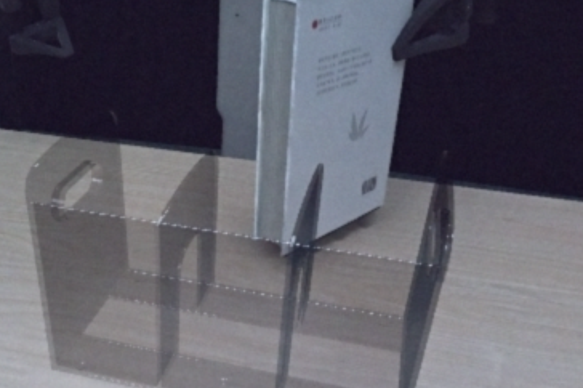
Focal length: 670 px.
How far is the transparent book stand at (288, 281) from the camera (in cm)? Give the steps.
Actual size ≈ 23.8 cm
Endpoints: (33, 251), (438, 300)
Size in pixels = √((438 − 33)² + (300 − 251)²) = 408 px
Depth = focal length × actual size / size in pixels = 670 × 23.8 / 408 = 39.1 cm
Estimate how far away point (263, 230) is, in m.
0.60
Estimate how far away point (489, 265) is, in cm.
60.3
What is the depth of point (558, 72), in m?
2.08
